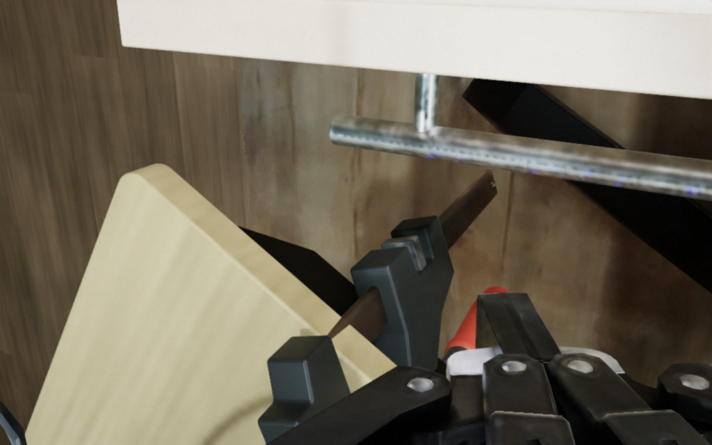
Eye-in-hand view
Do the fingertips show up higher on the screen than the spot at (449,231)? no
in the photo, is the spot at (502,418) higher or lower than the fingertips lower
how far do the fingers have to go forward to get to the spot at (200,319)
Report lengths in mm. around 96 mm
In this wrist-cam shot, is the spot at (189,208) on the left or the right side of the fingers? left
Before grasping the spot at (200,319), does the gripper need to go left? yes
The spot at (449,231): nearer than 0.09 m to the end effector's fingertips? no
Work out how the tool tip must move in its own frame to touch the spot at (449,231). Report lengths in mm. right by 8 mm, down by 29 mm, forward by 184 mm
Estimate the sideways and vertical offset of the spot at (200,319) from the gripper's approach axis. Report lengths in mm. left by 108 mm, down by 44 mm
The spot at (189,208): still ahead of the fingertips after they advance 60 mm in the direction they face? yes
